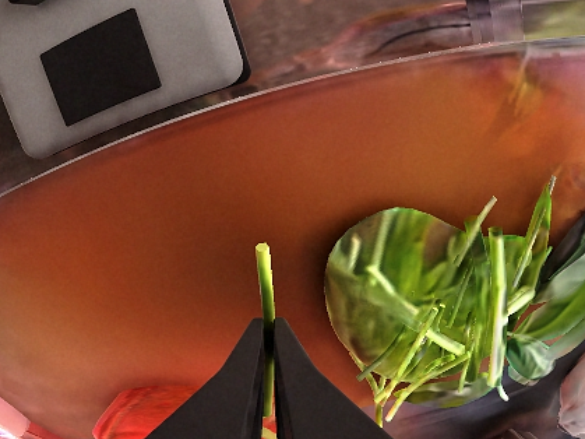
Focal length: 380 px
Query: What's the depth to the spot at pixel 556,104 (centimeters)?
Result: 14.3 cm
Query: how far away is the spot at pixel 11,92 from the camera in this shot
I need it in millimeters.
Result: 558 mm
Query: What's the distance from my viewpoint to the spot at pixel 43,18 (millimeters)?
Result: 511 mm
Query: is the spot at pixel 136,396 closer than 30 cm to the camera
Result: Yes
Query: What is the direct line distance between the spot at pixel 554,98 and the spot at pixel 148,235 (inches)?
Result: 7.7 in
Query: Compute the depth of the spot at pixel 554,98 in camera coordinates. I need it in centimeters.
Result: 14.2 cm
